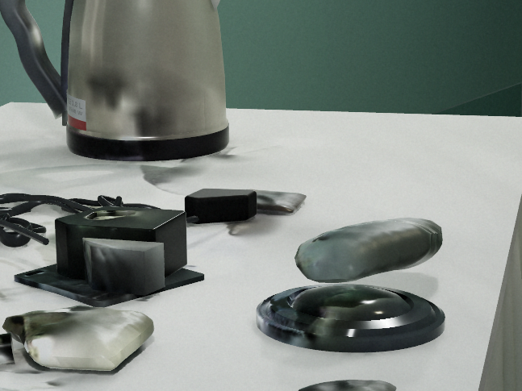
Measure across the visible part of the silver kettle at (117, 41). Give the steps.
True size ~ 21.6 cm
Edge pixels: (15, 41), (221, 41)
Apparent size = 221 - 15 = 206 px
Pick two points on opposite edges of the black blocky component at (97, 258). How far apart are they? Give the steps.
True size ~ 13.0 cm
Edge pixels: (13, 279), (187, 236)
Apparent size = sqrt((187 - 13)**2 + (279 - 236)**2) = 179 px
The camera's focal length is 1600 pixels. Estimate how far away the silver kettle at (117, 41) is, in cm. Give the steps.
Distance from the camera = focal length * true size / apparent size = 1600 * 21.6 / 206 = 167.8 cm
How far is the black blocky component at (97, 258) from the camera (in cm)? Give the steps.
Distance from the camera = focal length * true size / apparent size = 1600 * 13.0 / 179 = 116.2 cm
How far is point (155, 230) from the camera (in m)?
1.13
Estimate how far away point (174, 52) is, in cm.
156.1
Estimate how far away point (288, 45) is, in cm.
274.0
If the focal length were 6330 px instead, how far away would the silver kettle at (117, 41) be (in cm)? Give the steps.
Distance from the camera = focal length * true size / apparent size = 6330 * 21.6 / 206 = 663.7 cm
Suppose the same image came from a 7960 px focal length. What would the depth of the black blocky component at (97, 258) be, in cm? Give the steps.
Distance from the camera = focal length * true size / apparent size = 7960 * 13.0 / 179 = 578.1 cm
